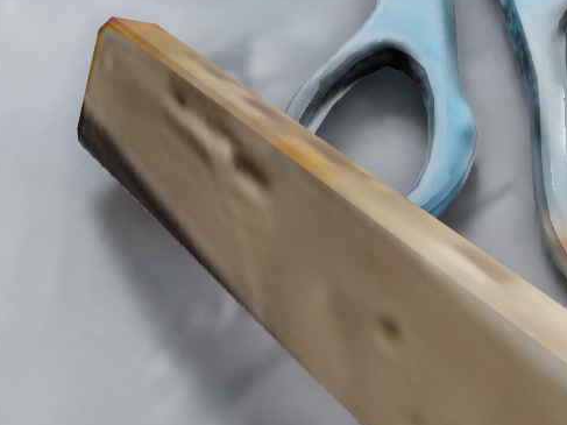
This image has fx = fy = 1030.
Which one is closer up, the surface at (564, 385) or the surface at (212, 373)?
the surface at (564, 385)

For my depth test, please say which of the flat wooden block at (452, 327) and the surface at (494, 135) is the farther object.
the surface at (494, 135)

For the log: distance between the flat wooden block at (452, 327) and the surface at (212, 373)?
~0.068 m

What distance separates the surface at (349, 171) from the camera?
~0.146 m

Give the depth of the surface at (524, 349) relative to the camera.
~0.114 m

